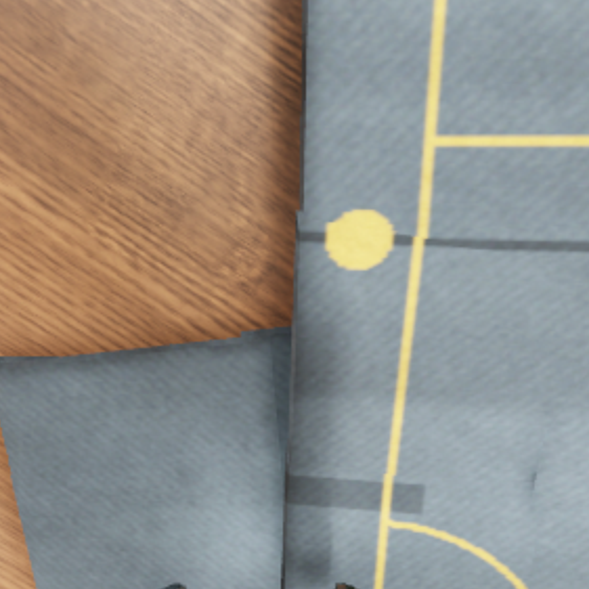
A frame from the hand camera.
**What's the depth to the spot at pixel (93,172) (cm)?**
17.5 centimetres

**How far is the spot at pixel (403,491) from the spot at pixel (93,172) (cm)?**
12.8 centimetres

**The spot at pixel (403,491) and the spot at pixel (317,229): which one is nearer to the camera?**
The spot at pixel (317,229)

